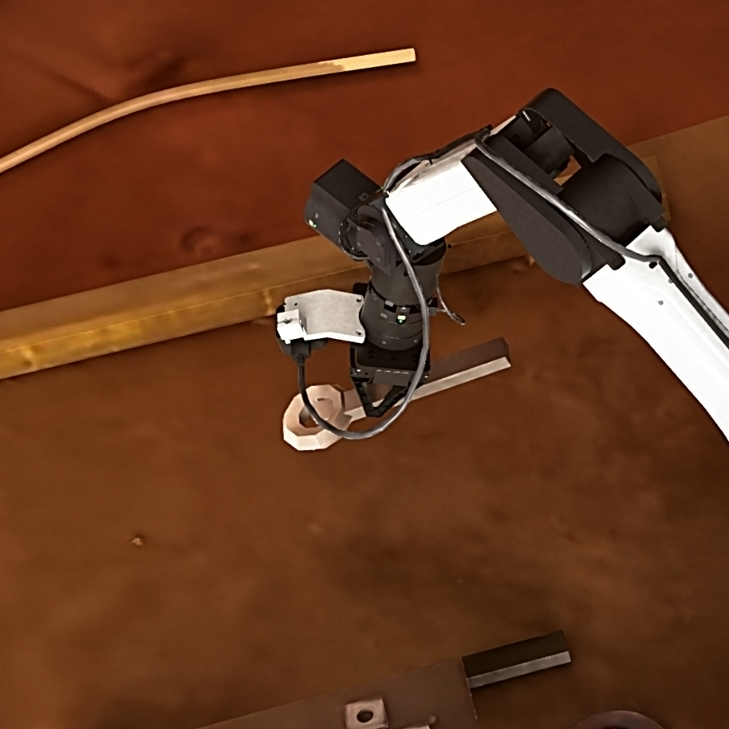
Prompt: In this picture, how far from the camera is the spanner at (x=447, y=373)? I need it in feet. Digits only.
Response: 7.7

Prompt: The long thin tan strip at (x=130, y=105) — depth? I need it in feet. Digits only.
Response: 9.4

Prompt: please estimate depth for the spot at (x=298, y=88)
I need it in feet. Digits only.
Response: 9.3

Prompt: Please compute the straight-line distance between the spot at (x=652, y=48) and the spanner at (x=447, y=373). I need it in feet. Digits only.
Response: 1.9

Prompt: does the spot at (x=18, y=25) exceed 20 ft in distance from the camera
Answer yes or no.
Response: no

